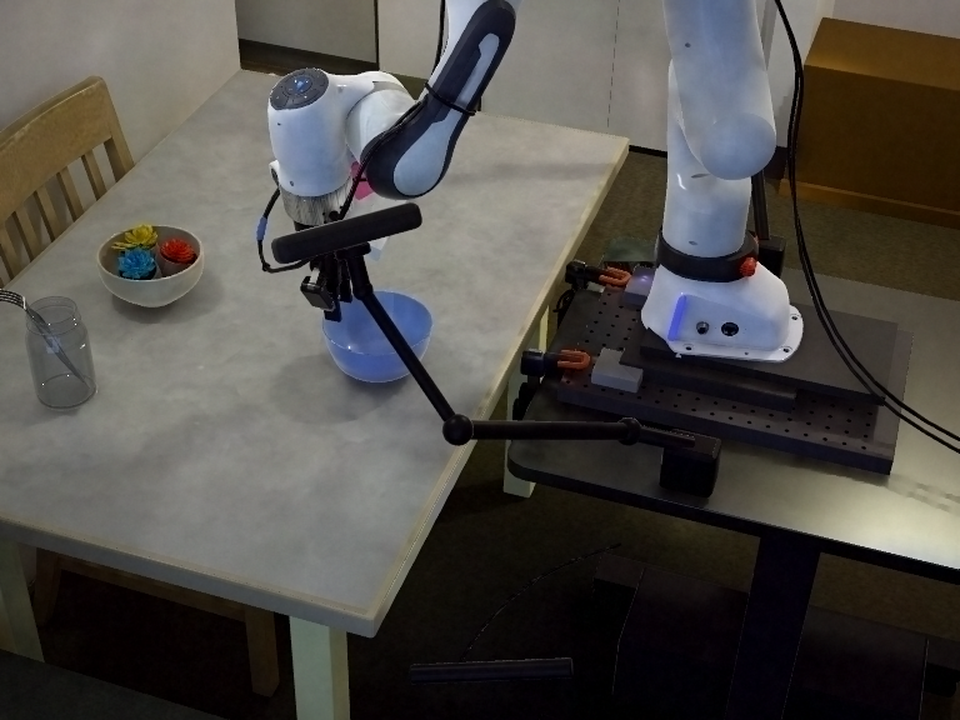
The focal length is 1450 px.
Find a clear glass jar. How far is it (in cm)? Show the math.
Pixel: (59, 364)
Edge pixels: (49, 296), (68, 409)
Span in pixels = √((68 − 49)² + (409 − 296)²) = 115 px
Physical span ≈ 15.1 cm
Distance from the camera = focal length × physical span / span in pixels = 1450 × 15.1 / 115 = 190.4 cm
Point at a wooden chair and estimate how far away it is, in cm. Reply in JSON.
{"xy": [53, 139], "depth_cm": 229.0}
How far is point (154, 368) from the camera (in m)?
1.982
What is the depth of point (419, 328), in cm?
200.4
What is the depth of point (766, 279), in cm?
196.9
